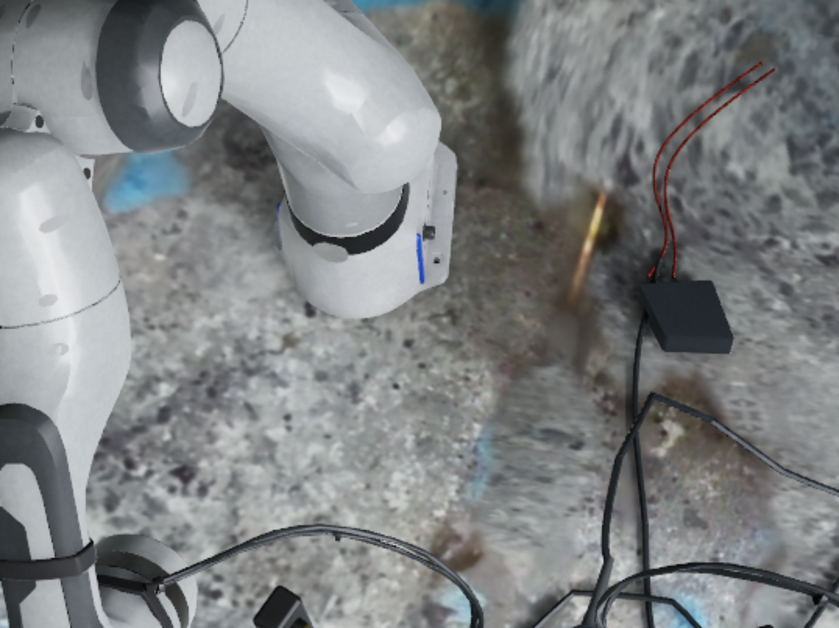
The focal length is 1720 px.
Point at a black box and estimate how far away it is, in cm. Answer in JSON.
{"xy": [669, 320], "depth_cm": 168.1}
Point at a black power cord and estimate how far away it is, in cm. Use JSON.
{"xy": [682, 407], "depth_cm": 150.5}
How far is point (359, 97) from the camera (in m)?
1.35
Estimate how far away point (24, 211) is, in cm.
108.1
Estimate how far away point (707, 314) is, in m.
1.68
